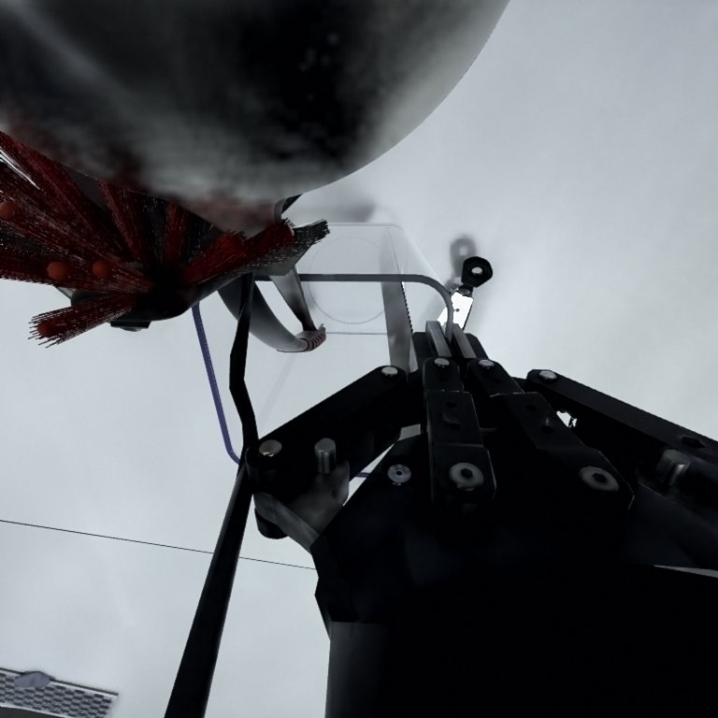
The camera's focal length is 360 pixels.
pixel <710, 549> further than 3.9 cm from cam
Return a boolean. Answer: true
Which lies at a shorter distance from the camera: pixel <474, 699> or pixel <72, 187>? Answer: Closer: pixel <474, 699>
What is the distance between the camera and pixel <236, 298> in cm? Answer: Maybe 14.0 cm.
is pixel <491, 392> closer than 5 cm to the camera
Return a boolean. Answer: false
